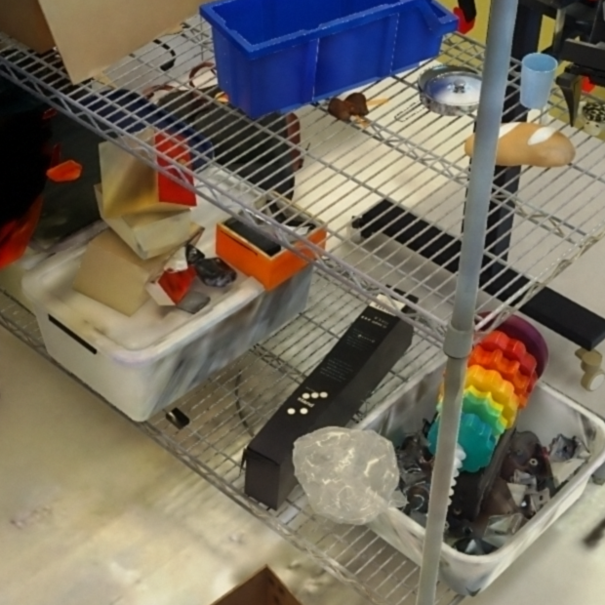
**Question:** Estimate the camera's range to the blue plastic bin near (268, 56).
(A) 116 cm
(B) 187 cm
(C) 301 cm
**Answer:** (B)

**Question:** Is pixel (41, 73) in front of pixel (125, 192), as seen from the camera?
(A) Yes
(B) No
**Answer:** (B)

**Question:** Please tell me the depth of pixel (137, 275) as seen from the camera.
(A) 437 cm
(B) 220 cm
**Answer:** (B)

